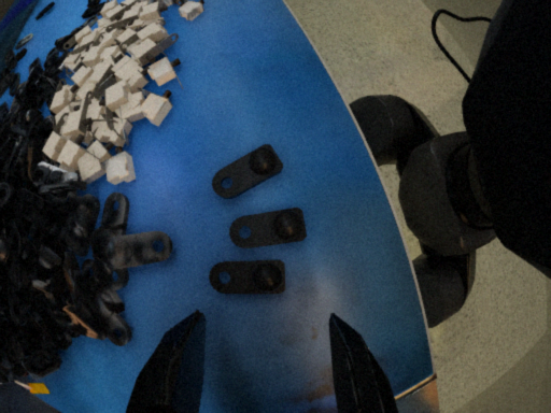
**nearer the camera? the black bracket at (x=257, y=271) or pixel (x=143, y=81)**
The black bracket at (x=257, y=271)

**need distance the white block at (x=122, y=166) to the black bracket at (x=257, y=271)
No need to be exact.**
11 cm

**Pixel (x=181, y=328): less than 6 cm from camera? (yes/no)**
No

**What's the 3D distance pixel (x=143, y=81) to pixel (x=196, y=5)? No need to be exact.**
10 cm

